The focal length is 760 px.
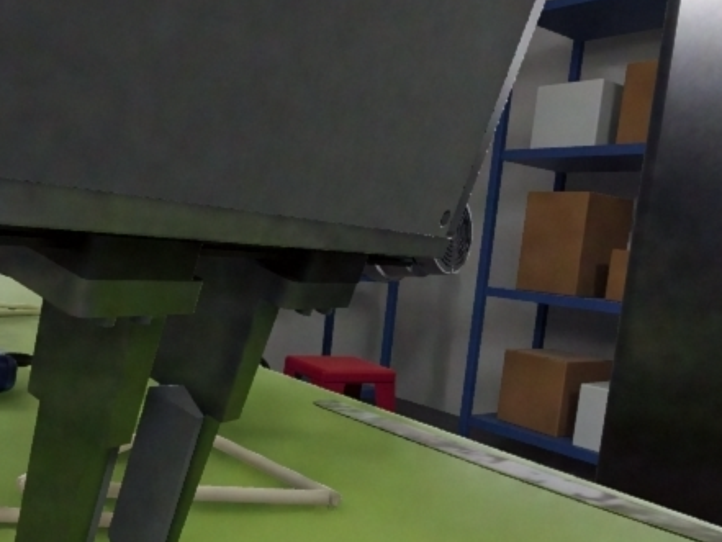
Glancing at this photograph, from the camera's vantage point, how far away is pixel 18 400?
0.34 m

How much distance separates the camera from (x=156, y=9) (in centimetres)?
9.7

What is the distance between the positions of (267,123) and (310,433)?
21.6 cm

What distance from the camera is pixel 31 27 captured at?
84 millimetres

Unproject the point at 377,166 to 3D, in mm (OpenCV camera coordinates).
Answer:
(3, -20, 157)

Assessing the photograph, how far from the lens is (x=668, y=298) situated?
17.17 inches

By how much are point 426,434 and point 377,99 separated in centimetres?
21.0

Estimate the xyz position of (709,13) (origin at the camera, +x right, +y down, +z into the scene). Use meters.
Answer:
(0.178, -0.130, 0.434)

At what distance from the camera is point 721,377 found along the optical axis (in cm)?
41.2

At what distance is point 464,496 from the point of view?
25.4cm

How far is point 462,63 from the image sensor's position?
171 millimetres

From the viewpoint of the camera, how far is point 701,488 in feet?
1.36

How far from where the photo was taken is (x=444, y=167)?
183 millimetres

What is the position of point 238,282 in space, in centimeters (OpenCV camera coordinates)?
(-2.6, 0.3, 16.0)

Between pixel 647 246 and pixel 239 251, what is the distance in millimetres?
354
